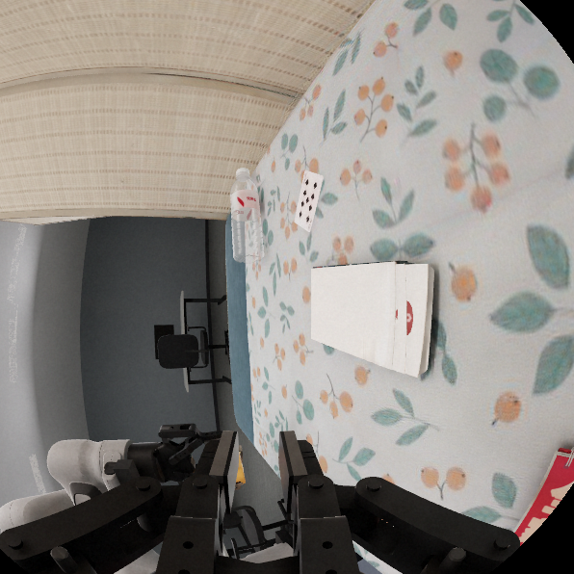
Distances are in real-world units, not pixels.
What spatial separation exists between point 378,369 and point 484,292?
0.137 m

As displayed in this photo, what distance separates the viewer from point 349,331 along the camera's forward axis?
267 mm

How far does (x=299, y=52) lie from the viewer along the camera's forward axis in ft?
1.188

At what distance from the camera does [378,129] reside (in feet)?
0.757

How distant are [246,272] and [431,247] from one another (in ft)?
1.665

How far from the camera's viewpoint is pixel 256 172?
57.4 centimetres

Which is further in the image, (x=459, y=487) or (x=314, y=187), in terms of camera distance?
(x=314, y=187)

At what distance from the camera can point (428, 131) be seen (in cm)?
17.7

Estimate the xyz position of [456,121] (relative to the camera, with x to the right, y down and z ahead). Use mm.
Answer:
(141, -128, 150)

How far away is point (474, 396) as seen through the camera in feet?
0.498

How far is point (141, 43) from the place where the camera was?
284 millimetres

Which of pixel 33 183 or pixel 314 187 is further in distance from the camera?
pixel 33 183

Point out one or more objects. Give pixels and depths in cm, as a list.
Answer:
- clear plastic water bottle (249, 230): 50.5 cm

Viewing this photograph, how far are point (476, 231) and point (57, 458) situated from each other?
614mm

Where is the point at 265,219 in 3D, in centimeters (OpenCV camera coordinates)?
(-4.4, -14.2, 52.9)

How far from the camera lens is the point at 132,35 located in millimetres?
248

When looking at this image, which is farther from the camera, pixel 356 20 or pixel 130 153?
pixel 130 153

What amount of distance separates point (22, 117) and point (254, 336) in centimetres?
88.7
